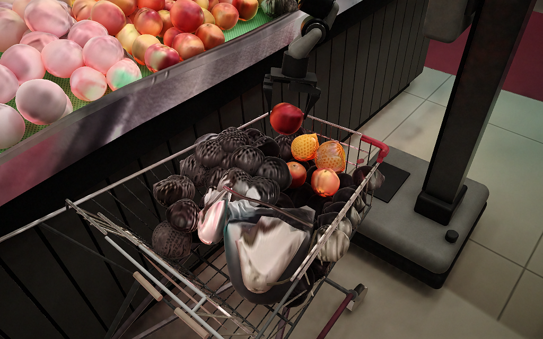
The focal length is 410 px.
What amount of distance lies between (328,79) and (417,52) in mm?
853

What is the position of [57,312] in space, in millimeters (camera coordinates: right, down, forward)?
(-578, 386, 1115)

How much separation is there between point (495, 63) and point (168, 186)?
0.895m

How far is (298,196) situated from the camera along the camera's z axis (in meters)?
1.124

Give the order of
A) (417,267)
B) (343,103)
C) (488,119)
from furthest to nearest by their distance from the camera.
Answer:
(343,103) > (417,267) > (488,119)

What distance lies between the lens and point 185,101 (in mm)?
1032

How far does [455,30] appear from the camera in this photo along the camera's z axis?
107.7 cm

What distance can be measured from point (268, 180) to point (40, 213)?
0.494m

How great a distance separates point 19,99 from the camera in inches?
30.02

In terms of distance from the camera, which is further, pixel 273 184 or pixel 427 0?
pixel 427 0

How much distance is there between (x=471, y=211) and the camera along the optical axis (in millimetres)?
1538

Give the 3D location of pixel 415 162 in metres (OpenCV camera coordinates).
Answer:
(0.604, -0.030, 1.735)

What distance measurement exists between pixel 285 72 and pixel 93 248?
693 millimetres

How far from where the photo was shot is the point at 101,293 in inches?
47.64

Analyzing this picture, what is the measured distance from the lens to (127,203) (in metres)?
1.130

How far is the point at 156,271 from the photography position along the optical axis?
136.1 cm

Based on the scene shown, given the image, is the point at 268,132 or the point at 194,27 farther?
the point at 268,132
